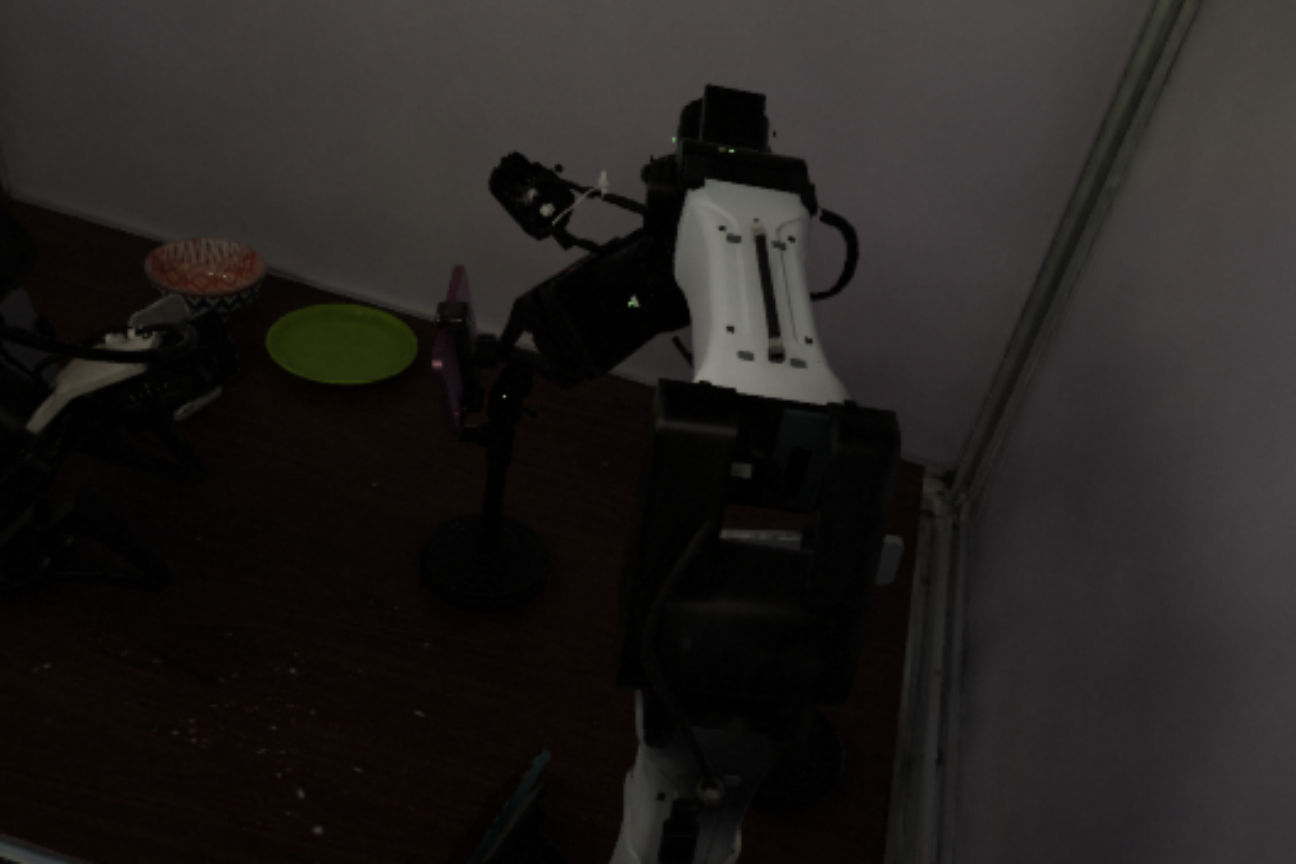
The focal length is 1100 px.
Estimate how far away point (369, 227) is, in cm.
125.2
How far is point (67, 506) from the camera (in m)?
0.580
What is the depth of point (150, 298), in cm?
118.5
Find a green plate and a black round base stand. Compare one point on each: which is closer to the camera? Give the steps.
Green plate: at (305, 342), depth ~ 116.4 cm
Black round base stand: at (462, 558), depth ~ 94.6 cm
Depths: 94.6 < 116.4
Answer: black round base stand
